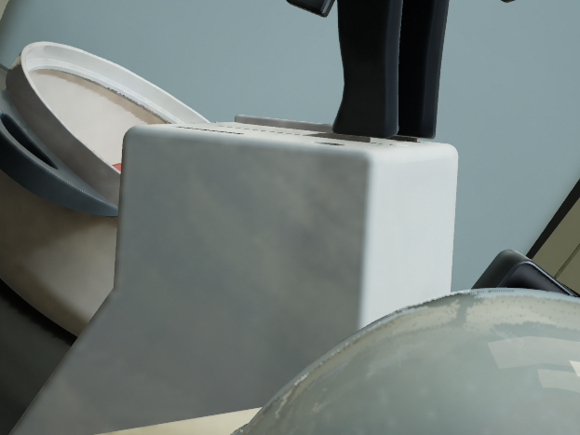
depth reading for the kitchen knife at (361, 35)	19.3 inches.
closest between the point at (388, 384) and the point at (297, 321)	The point at (388, 384).
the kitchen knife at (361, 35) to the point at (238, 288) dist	2.7 inches.
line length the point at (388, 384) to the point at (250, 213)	8.2 inches.
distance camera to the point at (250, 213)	18.7 inches.
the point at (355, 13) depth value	19.3 inches.
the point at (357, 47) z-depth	19.3 inches.
